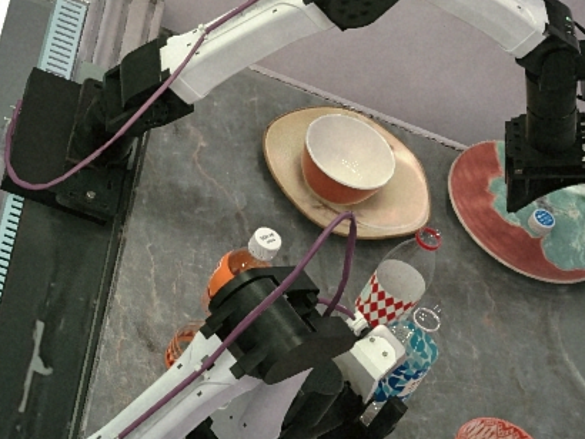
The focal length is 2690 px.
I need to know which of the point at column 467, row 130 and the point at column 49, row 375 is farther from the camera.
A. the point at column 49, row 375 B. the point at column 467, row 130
B
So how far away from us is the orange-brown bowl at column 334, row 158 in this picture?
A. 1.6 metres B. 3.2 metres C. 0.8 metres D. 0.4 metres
B
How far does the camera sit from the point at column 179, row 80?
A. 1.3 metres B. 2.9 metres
B
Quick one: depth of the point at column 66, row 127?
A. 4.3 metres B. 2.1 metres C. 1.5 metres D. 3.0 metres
D
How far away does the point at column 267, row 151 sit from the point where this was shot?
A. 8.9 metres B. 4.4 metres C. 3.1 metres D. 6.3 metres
C
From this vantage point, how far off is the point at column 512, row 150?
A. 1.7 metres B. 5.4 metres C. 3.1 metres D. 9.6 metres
C
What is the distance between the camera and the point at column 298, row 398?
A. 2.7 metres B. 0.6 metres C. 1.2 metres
A
